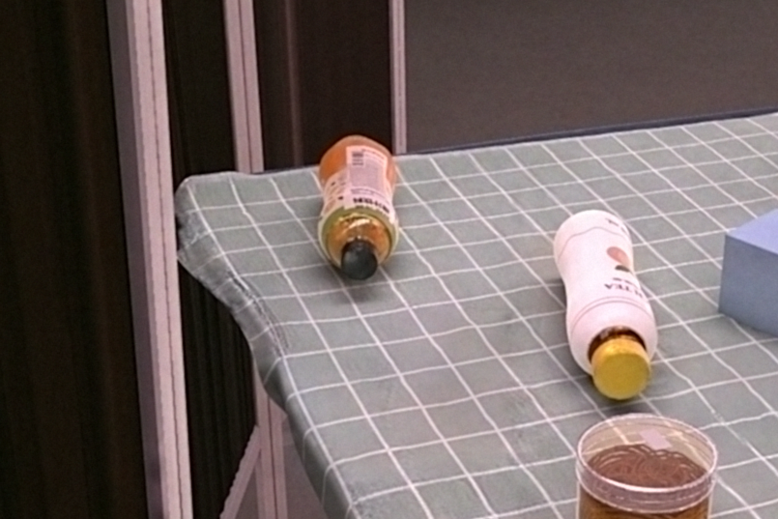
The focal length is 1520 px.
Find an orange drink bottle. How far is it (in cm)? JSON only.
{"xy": [356, 161], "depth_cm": 131.0}
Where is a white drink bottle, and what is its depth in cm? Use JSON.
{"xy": [597, 265], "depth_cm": 114.9}
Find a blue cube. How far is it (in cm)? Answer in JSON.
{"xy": [773, 295], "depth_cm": 116.3}
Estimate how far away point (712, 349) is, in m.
1.16
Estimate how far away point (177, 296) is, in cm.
62.3
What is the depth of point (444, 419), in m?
1.07
